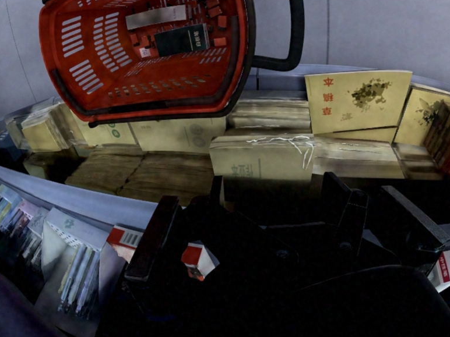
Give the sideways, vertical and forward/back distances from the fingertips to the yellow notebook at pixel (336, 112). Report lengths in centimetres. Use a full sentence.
Your fingertips get to the yellow notebook at pixel (336, 112) if you move the hand 21.6 cm to the right, 2.8 cm up and 32.9 cm forward.
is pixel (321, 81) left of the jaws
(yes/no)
No.
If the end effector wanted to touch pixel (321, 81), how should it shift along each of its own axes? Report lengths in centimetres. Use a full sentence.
The TCP reaches pixel (321, 81) after a tool-frame translation of 16.4 cm to the right, 9.8 cm up and 30.9 cm forward.
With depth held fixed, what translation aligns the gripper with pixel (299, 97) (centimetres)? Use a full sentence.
The lateral and vertical move bringing the gripper in line with pixel (299, 97) is 12.4 cm to the right and 5.5 cm up.
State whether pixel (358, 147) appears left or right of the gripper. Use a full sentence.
To bring the tool in line with pixel (358, 147), nudge it right.
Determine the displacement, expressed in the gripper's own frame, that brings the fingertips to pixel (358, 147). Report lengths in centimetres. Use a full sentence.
In the end effector's own frame, reaching pixel (358, 147) takes a move of 29.4 cm to the right, 5.9 cm down and 32.2 cm forward.
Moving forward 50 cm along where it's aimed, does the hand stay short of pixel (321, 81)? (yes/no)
No.
